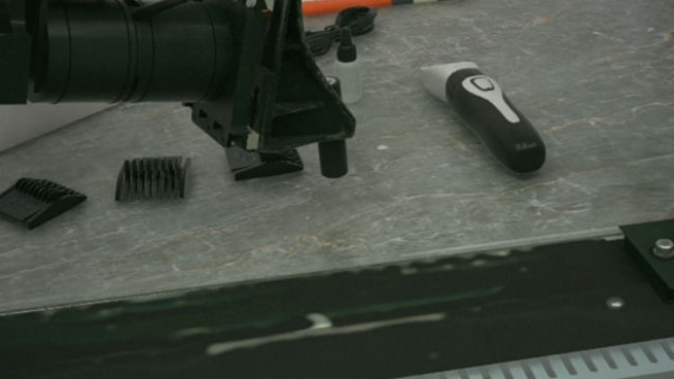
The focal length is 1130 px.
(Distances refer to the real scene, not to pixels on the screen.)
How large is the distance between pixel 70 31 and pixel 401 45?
0.450 meters

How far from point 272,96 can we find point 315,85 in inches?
1.73

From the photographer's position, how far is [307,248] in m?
0.689

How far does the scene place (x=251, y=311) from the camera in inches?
24.97

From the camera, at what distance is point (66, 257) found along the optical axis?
69.0cm

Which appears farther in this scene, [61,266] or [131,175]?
[131,175]

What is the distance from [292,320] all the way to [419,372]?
86 mm

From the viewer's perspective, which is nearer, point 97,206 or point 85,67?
point 85,67

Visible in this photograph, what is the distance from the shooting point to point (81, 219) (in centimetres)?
73.1

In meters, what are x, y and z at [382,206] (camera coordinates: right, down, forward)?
(0.029, 0.011, 0.732)

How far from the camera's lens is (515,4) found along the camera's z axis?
106.3 centimetres

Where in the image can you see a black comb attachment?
(45, 201)

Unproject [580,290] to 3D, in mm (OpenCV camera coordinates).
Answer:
(139, 58, 640)

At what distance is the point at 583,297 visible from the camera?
628mm

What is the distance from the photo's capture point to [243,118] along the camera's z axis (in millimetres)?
634

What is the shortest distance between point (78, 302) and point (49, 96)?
0.128 m

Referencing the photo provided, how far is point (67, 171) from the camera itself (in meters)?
0.793

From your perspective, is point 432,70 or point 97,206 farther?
point 432,70
